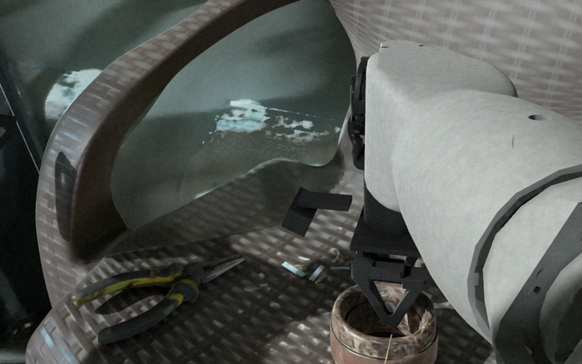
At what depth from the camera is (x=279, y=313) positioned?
0.734 meters

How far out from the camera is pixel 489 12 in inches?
30.51

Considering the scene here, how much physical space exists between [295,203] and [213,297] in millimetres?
154

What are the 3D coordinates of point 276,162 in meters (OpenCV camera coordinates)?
(-0.019, -0.026, 0.909)

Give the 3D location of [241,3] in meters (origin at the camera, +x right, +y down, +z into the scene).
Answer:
(-0.059, -0.210, 0.821)

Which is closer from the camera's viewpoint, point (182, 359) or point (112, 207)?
point (182, 359)

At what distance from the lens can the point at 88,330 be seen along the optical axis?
2.185ft

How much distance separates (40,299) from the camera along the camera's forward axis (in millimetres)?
1135

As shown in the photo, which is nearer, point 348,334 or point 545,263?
point 545,263

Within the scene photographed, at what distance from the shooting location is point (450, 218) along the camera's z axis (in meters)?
0.302

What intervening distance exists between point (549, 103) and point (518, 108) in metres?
0.454

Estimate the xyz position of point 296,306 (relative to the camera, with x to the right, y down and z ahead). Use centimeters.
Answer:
(0.6, 13.3, 74.6)

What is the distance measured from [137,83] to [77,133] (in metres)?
0.079

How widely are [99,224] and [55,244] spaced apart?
4.8 centimetres

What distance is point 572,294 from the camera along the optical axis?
239 mm

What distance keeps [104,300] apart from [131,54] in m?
0.264

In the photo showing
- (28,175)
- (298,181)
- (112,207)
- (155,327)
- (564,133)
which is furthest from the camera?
(28,175)

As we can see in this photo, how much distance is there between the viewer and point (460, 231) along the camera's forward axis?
0.294 meters

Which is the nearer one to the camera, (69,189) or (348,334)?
(348,334)

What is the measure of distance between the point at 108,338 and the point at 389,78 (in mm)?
369

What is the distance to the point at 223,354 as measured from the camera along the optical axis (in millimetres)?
669

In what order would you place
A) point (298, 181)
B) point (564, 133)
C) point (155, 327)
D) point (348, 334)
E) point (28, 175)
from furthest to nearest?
point (28, 175) > point (298, 181) > point (155, 327) > point (348, 334) > point (564, 133)

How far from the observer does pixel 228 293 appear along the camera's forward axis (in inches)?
29.25
